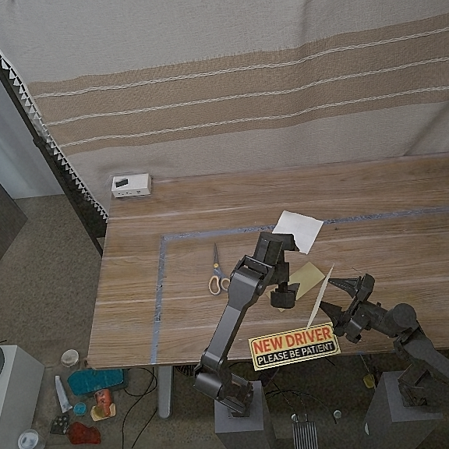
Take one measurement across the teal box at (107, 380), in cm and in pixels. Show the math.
Actual span ≈ 26.8 cm
Edge pixels: (70, 387), (128, 377)
Span in the image = √((128 - 70)² + (387 - 377)²) = 59 px
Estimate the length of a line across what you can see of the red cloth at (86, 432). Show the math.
Actual span ≈ 15.6 cm
Edge pixels: (65, 433), (99, 432)
Span in the image = √((99 - 65)² + (433 - 432)²) = 34 px
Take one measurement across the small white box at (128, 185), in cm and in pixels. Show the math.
Actual span ≈ 14.6 cm
Edge pixels: (112, 187), (151, 183)
Span in the image = √((151 - 112)² + (187 - 183)²) = 39 px
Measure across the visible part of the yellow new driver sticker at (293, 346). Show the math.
Actual span ≈ 26.4 cm
Edge pixels: (251, 355), (336, 337)
Span in the image = √((336 - 251)² + (355 - 337)²) = 87 px
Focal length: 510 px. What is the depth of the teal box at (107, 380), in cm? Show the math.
Distance from the camera = focal length · actual span / span in the image = 510 · 26.8 / 59 = 231.7 cm
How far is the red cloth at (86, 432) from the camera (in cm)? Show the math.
Distance from the camera = focal length · actual span / span in the image = 510 · 15.6 / 34 = 234.0 cm
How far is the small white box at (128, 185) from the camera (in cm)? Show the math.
Distance from the camera = focal length · actual span / span in the image = 510 · 14.6 / 39 = 190.9 cm
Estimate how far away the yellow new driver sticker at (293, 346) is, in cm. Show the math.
Distance from the camera = focal length · actual span / span in the image = 510 · 26.4 / 87 = 154.8 cm
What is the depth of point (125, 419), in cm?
237.9
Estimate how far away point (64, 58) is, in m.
1.492
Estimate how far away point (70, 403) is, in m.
2.451
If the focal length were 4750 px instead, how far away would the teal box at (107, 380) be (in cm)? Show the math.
Distance from the camera = focal length · actual span / span in the image = 4750 · 26.8 / 59 = 2157.6 cm
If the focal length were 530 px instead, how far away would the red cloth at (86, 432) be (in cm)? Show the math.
Distance from the camera = focal length · actual span / span in the image = 530 · 15.6 / 34 = 243.2 cm
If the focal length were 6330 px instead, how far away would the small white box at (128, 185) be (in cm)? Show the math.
Distance from the camera = focal length · actual span / span in the image = 6330 · 14.6 / 39 = 2369.7 cm
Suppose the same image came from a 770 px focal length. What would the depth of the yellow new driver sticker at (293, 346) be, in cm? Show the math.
Distance from the camera = focal length · actual span / span in the image = 770 · 26.4 / 87 = 233.7 cm
